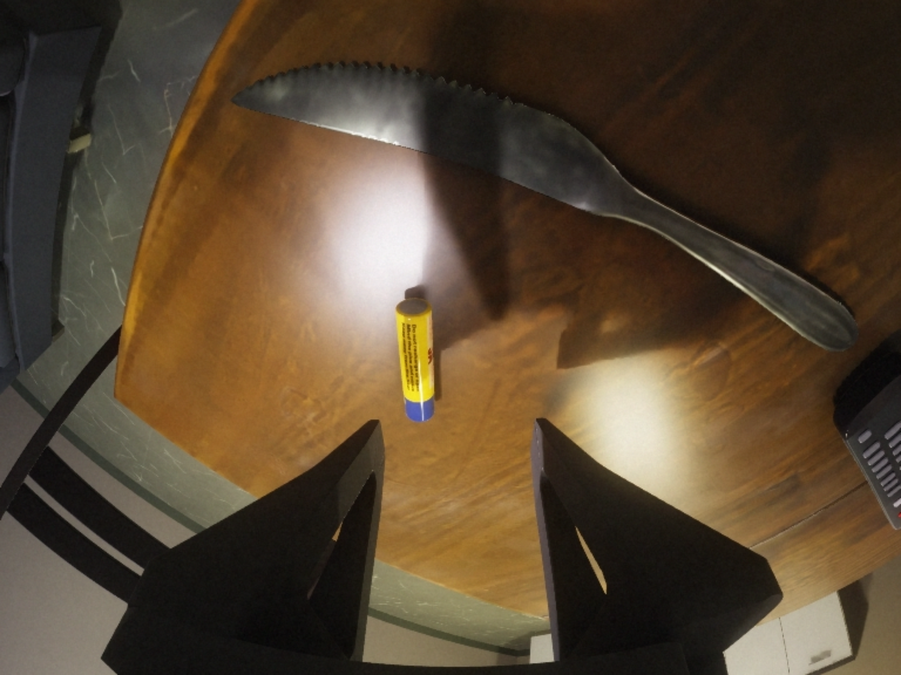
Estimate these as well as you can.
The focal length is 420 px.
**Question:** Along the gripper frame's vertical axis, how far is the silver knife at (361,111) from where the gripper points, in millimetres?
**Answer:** up 85 mm

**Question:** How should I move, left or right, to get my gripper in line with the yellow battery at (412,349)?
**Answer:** left

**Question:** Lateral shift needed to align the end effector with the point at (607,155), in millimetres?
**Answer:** right 36 mm

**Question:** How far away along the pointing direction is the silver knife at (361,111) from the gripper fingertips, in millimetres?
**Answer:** 15 mm

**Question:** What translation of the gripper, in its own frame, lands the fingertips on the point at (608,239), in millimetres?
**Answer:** right 39 mm; up 53 mm; forward 15 mm

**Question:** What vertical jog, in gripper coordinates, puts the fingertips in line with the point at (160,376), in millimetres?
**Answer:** down 15 mm

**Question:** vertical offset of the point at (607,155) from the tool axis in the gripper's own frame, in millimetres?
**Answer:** up 76 mm

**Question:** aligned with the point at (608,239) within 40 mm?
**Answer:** no

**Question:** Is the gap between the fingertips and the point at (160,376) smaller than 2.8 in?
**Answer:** no

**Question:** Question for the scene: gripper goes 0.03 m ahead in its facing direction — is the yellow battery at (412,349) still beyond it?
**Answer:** no

